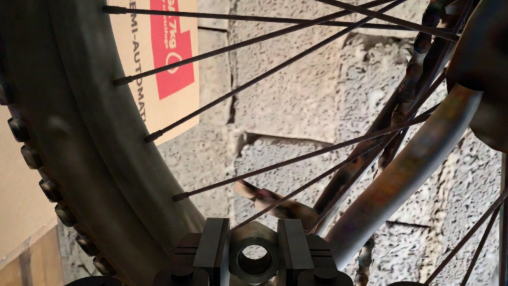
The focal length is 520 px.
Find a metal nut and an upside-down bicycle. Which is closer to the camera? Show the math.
Metal nut: pixel (243, 269), depth ≈ 15.2 cm
Upside-down bicycle: pixel (74, 85), depth ≈ 24.8 cm
Compare the depths: 15.2 < 24.8
Closer to the camera: metal nut
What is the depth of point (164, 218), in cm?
27.0
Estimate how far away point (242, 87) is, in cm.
25.4
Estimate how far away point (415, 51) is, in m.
0.255
